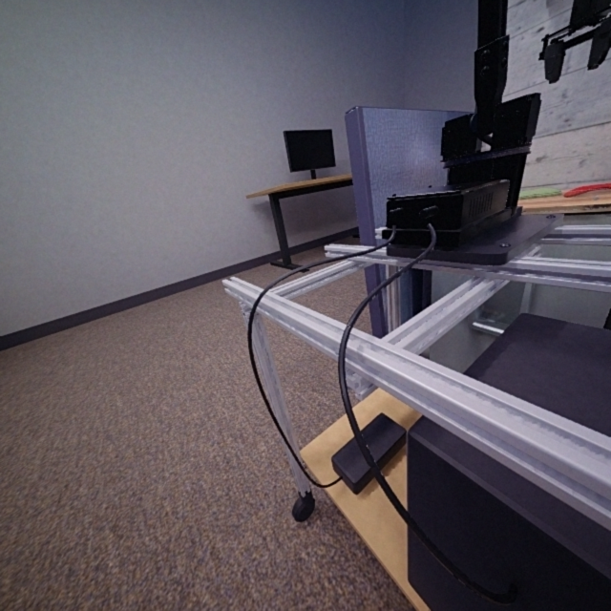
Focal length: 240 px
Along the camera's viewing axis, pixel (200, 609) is 42.5 centimetres out.
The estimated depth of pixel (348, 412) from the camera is 12.6 centimetres.
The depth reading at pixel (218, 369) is 106.5 centimetres.
